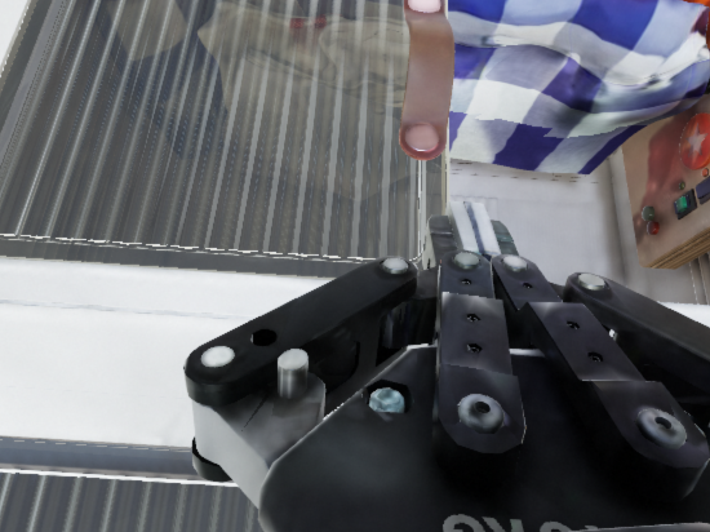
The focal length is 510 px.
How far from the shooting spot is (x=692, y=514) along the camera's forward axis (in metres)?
0.072

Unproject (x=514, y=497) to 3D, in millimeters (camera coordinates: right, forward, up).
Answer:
(22, 72, -31)

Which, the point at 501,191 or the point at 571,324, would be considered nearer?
the point at 571,324

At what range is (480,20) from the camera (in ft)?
1.051

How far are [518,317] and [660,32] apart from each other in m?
0.286

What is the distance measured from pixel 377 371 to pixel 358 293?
0.074ft

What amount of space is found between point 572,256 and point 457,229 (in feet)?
1.345

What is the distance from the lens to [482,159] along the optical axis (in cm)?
49.6

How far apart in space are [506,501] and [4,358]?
0.586 feet

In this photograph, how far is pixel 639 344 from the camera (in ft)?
0.357

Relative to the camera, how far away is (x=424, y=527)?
67 mm

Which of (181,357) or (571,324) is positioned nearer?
(571,324)

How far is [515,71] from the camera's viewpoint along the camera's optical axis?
379mm

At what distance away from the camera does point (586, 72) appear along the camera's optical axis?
357mm

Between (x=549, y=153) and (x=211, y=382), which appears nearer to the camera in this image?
(x=211, y=382)

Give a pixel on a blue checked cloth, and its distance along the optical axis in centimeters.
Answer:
(639,63), 32.0 centimeters

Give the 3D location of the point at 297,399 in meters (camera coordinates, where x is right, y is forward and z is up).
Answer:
(-0.010, 0.092, -0.023)

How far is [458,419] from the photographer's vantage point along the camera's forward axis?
7.3 centimetres
